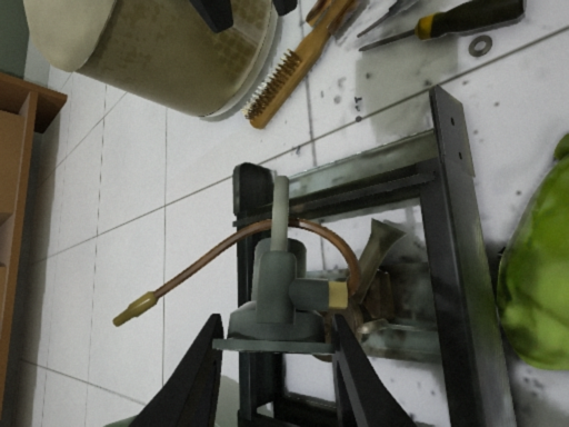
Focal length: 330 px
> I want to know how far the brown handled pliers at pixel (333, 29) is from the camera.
42.2 cm
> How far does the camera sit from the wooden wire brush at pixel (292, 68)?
47.3 cm
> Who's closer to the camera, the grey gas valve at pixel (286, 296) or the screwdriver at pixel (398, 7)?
The grey gas valve
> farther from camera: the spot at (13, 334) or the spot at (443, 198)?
The spot at (13, 334)
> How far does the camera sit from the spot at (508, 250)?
27.0 cm
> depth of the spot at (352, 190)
31.2 cm
